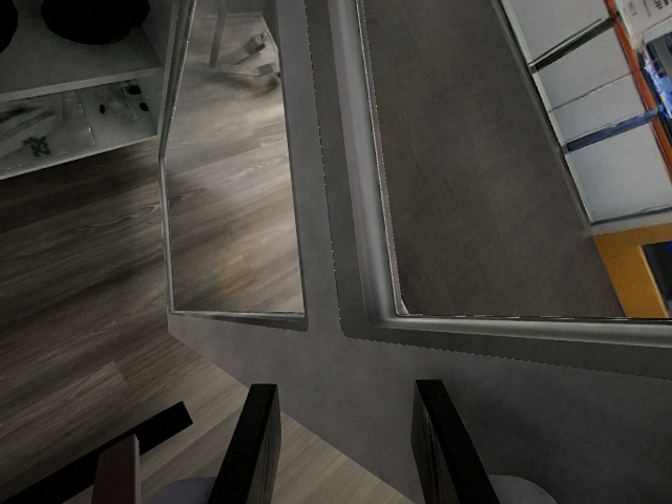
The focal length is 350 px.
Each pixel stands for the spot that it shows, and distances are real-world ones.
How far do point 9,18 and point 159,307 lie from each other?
79.0cm

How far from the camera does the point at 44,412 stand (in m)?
0.952

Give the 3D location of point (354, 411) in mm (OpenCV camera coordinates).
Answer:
(8, 69, 150)

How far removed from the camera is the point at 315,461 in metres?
1.316

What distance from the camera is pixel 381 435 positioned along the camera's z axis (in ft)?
0.439

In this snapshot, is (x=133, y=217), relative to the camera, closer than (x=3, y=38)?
No

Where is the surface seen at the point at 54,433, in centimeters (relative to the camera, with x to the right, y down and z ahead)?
(-78.0, 50.1, 95.5)

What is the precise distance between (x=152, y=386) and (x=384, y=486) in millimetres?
1028

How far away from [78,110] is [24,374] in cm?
74.3

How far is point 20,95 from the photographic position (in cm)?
67.4

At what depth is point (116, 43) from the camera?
2.497 feet

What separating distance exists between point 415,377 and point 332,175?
0.092 m

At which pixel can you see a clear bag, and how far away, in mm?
[118,92], 1006 mm

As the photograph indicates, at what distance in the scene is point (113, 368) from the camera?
41.09 inches

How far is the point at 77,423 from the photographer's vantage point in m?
0.983

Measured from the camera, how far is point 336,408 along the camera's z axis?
16.3 centimetres

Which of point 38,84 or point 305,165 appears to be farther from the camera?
point 38,84

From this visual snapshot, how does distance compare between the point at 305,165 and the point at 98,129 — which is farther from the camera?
the point at 98,129
